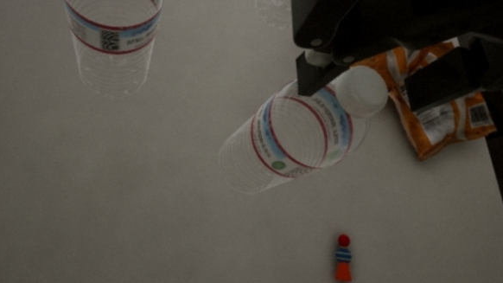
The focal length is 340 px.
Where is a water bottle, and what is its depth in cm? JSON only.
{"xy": [257, 163], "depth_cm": 26.0}
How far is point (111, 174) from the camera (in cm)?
30.8
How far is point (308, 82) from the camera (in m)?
0.16
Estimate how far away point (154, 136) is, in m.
0.33
